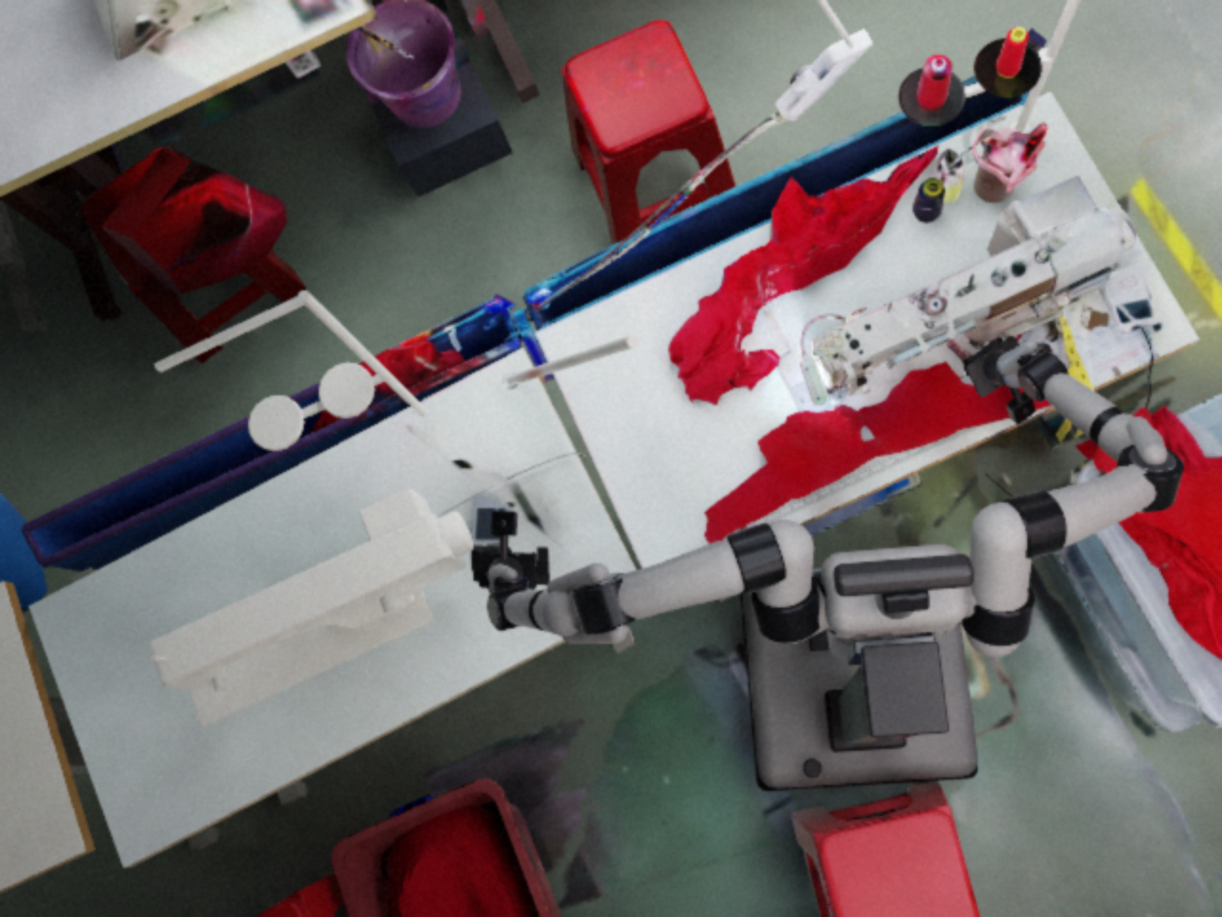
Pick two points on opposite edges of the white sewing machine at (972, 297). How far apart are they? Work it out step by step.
Actual size ≈ 62.7 cm
Opposite edges: (794, 402), (1113, 216)
Size in the image = √((1113 − 794)² + (402 − 216)²) = 369 px
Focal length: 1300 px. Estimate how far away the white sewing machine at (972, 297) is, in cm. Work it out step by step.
Depth = focal length × actual size / size in the image = 1300 × 62.7 / 369 = 220.9 cm
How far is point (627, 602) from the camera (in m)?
1.803
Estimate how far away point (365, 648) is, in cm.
239.1
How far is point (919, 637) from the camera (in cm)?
191.4
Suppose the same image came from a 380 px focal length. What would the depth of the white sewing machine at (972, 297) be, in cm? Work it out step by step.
Depth = focal length × actual size / size in the image = 380 × 62.7 / 369 = 64.6 cm
